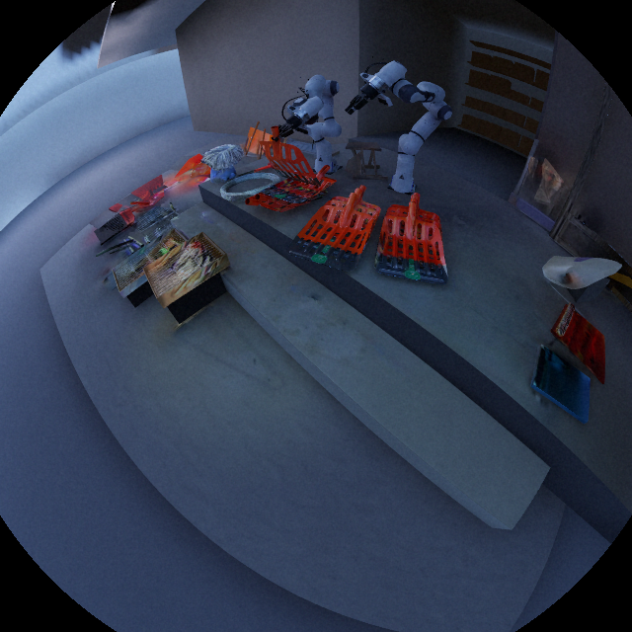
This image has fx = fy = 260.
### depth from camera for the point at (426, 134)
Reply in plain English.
Judging by eye, the point at (426, 134) is 116.9 centimetres from the camera.

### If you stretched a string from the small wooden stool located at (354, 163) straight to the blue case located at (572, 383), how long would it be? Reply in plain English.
The actual distance between the small wooden stool located at (354, 163) and the blue case located at (572, 383) is close to 179.9 centimetres.

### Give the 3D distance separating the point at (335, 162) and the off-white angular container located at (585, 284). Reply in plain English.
From the point at (335, 162) to the off-white angular container located at (585, 284) it is 183.1 centimetres.

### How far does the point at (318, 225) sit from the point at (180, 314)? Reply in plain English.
The Euclidean distance from the point at (180, 314) to the point at (318, 225) measures 87.8 centimetres.

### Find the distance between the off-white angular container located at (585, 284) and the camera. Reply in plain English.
Seen from the camera, the off-white angular container located at (585, 284) lies at a depth of 75.9 centimetres.

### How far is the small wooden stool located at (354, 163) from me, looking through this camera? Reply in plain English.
The range from the camera to the small wooden stool located at (354, 163) is 156.9 centimetres.

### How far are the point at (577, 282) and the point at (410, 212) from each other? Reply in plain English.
Going straight from the point at (577, 282) to the point at (410, 212) covers 94.9 centimetres.

